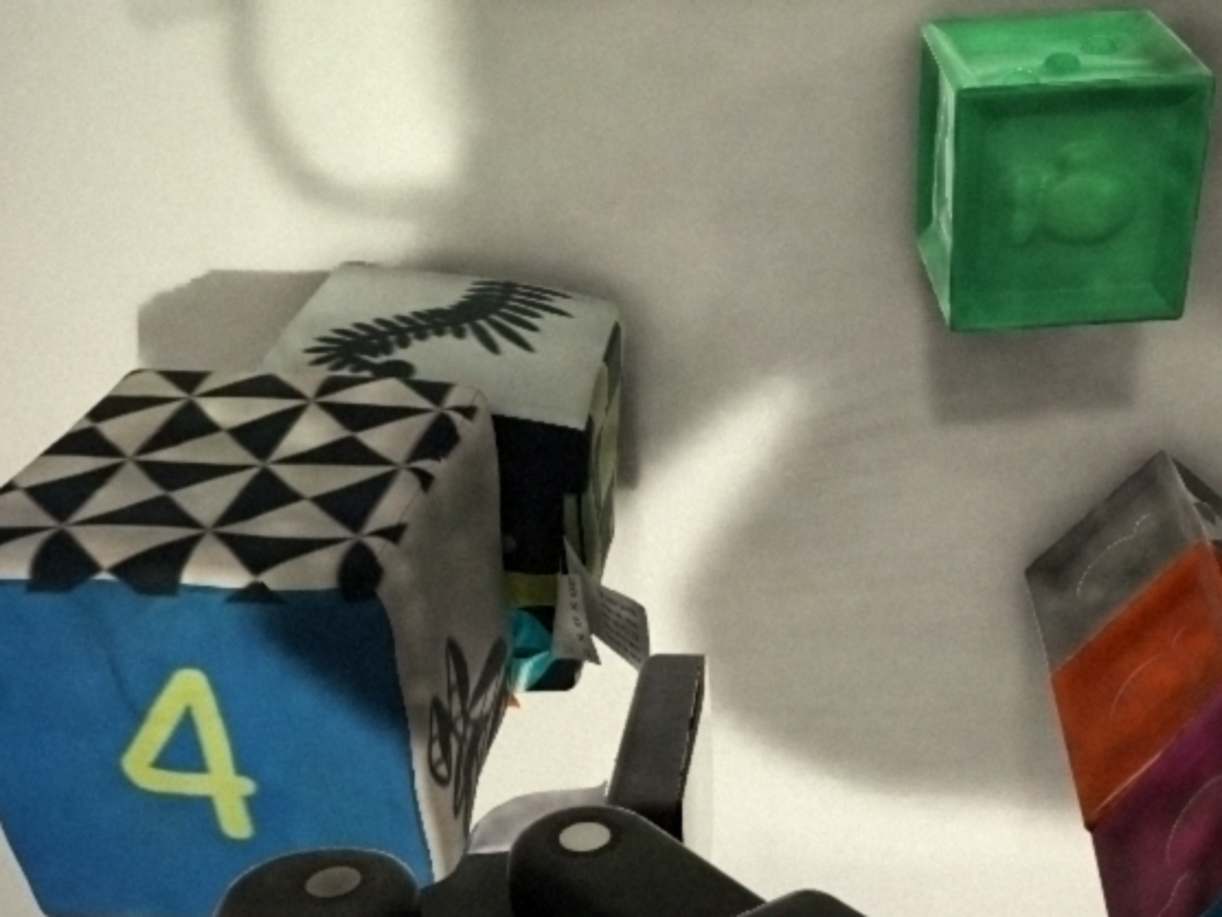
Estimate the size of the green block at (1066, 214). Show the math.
Actual span ~ 7.5 cm
Opposite edges: (1066, 13), (1066, 326)
Apparent span = 326 - 13 = 313 px
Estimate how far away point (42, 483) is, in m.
0.25
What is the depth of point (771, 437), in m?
0.39
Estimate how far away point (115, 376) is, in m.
0.39
